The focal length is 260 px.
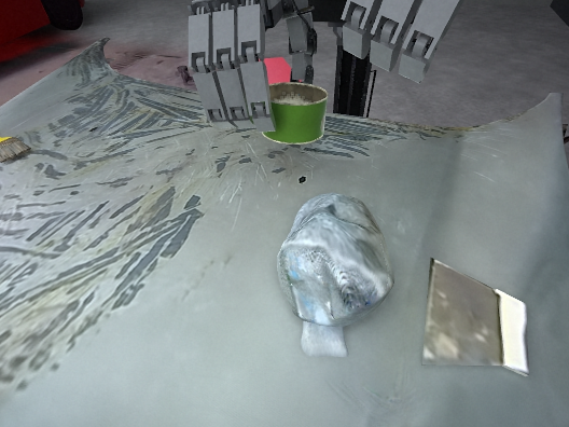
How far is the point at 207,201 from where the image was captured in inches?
16.79

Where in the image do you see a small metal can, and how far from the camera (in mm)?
[300, 116], 359 mm

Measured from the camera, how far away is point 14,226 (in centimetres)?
42.2

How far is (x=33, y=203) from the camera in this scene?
1.491 ft

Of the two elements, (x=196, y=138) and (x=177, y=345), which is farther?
(x=196, y=138)

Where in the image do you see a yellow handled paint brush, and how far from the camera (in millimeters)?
(8,146), 568 millimeters

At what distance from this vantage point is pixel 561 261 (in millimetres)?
350

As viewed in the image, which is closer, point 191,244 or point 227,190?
point 191,244

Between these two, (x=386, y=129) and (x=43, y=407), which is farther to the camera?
(x=386, y=129)

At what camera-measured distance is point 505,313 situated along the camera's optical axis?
0.942 ft

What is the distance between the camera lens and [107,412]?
0.259 m

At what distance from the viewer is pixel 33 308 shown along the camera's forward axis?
331 mm

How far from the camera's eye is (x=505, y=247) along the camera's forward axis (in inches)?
13.86

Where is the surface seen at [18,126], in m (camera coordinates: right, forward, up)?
(-0.615, 0.659, 0.198)

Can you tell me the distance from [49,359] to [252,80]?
38.7 centimetres

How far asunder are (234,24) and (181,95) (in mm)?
442

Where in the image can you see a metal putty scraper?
(459, 305)

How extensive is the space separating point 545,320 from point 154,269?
1.631ft

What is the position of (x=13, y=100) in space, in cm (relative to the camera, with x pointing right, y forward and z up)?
(-73.3, 77.5, 30.2)

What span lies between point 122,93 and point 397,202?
0.760 meters
